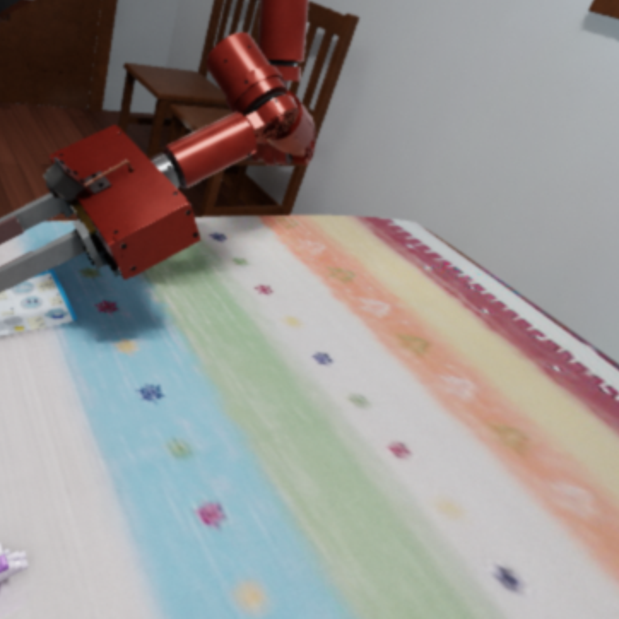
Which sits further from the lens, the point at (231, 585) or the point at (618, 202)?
the point at (618, 202)
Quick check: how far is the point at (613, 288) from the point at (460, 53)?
79 centimetres
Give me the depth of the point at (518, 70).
157 centimetres
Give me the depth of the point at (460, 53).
169 centimetres
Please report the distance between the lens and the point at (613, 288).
150 centimetres
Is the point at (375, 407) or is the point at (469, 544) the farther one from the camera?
the point at (375, 407)
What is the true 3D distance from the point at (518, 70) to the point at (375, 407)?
136 centimetres
